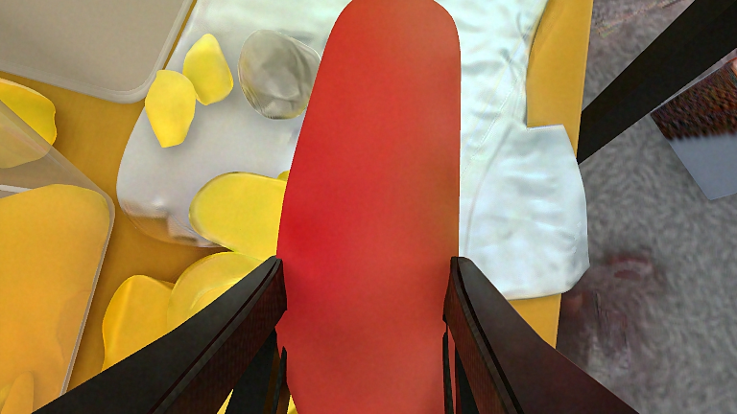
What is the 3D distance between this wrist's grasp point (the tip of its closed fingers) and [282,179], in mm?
197

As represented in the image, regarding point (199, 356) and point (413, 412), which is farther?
point (413, 412)

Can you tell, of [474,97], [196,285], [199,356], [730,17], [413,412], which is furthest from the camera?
[730,17]

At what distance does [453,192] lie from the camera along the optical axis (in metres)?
0.099

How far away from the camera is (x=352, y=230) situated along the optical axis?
0.095 metres

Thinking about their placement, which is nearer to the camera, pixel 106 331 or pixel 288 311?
pixel 288 311

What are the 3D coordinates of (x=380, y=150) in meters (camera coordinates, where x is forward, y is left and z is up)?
(0.100, -0.003, 0.012)

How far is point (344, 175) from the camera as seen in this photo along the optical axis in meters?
0.098

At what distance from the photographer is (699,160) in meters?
0.775

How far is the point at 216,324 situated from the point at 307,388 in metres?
0.030

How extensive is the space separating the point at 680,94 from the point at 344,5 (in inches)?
26.64

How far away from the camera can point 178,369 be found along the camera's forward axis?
57 millimetres

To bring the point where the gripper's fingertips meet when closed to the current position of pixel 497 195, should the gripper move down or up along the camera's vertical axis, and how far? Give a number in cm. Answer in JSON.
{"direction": "up", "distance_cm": 2.3}

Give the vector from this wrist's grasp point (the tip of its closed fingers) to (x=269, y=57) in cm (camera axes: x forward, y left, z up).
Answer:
(18.1, 6.0, 10.8)

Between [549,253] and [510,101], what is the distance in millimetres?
100

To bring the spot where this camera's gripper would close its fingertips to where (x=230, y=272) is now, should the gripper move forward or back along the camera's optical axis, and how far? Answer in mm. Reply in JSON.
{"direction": "forward", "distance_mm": 168}

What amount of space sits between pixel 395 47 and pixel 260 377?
7.7 cm

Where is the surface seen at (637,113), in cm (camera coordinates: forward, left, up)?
(57.4, -33.6, 11.7)

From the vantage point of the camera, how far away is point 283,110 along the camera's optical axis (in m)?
0.283

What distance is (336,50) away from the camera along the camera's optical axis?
0.106 m

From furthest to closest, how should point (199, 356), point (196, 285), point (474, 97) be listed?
1. point (474, 97)
2. point (196, 285)
3. point (199, 356)

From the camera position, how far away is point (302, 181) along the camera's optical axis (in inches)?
3.88

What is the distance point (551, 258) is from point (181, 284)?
0.221 m

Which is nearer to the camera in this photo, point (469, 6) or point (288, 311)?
point (288, 311)

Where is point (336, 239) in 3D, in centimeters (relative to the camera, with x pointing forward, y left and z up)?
(9.5, 0.7, -0.7)

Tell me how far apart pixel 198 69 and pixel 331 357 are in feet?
0.853

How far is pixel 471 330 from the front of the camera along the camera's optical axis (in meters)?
0.066
